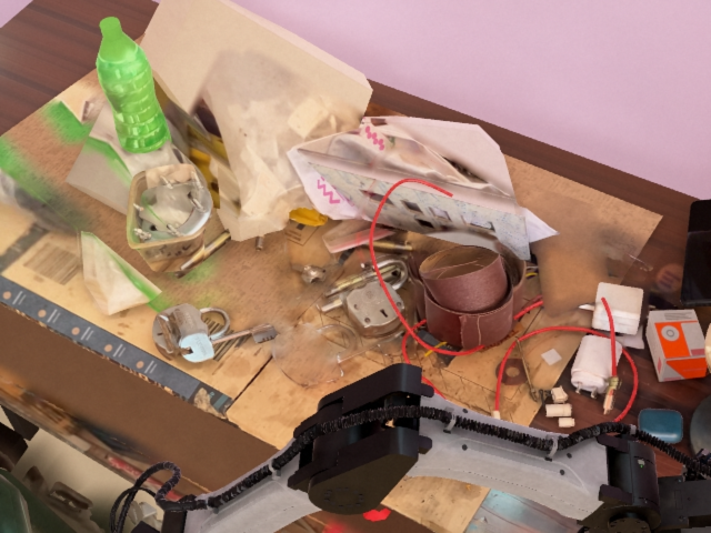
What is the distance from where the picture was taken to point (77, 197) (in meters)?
1.757

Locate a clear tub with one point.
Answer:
(157, 247)

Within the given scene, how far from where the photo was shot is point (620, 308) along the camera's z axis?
1.505 m

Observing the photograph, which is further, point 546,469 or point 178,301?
point 178,301

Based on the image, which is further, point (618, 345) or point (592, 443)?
point (618, 345)

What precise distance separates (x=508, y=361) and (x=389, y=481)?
51.5 cm

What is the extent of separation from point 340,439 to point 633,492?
0.260m

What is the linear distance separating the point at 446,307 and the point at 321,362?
0.583 ft

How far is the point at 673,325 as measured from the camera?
146.3cm

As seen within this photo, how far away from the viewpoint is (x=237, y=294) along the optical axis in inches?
63.58

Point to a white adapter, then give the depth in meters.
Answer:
[628, 320], 1.498 meters

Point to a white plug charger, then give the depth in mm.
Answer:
(587, 366), 1467 mm

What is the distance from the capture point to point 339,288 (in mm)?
1593

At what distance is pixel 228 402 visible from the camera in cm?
150.6

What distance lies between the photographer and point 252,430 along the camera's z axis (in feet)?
4.847

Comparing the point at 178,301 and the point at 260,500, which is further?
the point at 178,301

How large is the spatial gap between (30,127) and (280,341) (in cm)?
59.1

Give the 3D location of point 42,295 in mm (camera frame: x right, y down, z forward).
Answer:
(-423, 40, 1643)

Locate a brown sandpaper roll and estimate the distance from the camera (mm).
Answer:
(467, 283), 1456 mm

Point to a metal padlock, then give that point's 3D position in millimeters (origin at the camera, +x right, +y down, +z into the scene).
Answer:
[179,327], at (-228, 78, 1569)

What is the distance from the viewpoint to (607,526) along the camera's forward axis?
1.082 meters

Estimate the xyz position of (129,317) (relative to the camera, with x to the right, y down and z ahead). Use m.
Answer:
(-0.299, 0.067, 1.607)

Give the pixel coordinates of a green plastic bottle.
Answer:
(118, 69)
